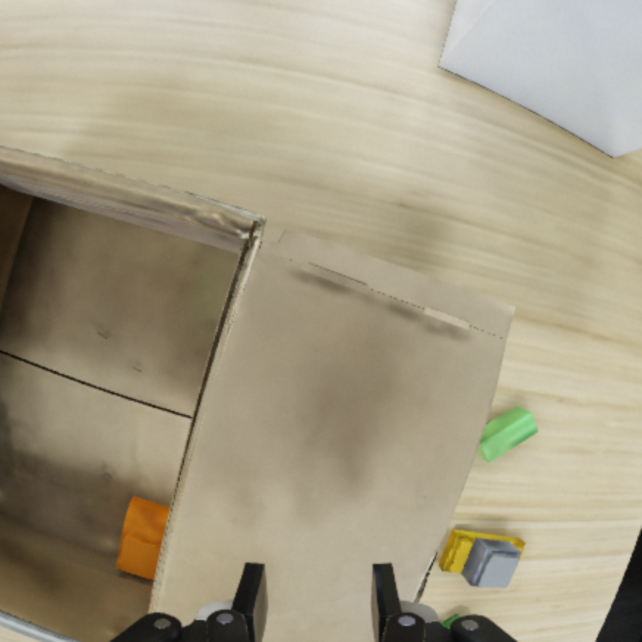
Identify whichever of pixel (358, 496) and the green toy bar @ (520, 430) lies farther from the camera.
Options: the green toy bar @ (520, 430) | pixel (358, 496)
the green toy bar @ (520, 430)
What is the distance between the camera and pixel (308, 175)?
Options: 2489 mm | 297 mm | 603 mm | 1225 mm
297 mm
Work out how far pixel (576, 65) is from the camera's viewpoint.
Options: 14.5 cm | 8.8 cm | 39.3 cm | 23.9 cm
23.9 cm
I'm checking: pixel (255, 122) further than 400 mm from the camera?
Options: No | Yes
No
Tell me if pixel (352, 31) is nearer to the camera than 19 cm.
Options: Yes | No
No
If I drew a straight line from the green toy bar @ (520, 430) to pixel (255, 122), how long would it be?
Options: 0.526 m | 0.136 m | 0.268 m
0.268 m
